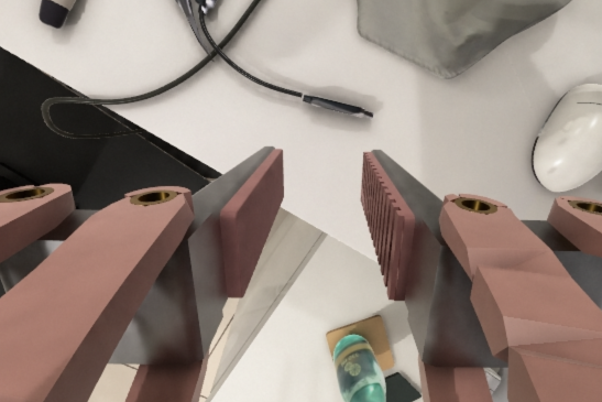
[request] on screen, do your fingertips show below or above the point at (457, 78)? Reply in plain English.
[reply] In the photo, the fingertips are below the point at (457, 78).
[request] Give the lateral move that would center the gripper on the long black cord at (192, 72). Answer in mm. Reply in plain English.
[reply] The left-right offset of the long black cord at (192, 72) with respect to the end effector is 98 millimetres to the left.
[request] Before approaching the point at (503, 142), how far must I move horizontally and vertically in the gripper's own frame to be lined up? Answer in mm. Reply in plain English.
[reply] The in-plane displacement from the gripper axis to the point at (503, 142) amounts to 165 millimetres to the right and 17 millimetres down.
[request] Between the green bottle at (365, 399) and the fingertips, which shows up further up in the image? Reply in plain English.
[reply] In the image, the fingertips appear further up.
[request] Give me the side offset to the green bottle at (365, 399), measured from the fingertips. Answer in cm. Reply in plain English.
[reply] The arm's lateral step to align the jaws with the green bottle at (365, 399) is 4.8 centimetres to the right.
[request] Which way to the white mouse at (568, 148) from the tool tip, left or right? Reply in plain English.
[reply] With respect to the fingers, the white mouse at (568, 148) is located on the right.
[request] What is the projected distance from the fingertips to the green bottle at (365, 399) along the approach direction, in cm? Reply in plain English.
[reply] The along-axis distance from the fingertips to the green bottle at (365, 399) works out to 15.5 centimetres.
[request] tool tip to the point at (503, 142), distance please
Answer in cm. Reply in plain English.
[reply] Measured at the fingertips, my distance to the point at (503, 142) is 22.8 centimetres.
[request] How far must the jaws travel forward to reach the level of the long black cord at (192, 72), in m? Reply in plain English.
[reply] The along-axis distance from the fingertips to the long black cord at (192, 72) works out to 0.123 metres.
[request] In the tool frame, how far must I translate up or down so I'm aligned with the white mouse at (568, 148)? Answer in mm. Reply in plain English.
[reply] The gripper's vertical error to the white mouse at (568, 148), expressed in its own frame, is 18 millimetres down.
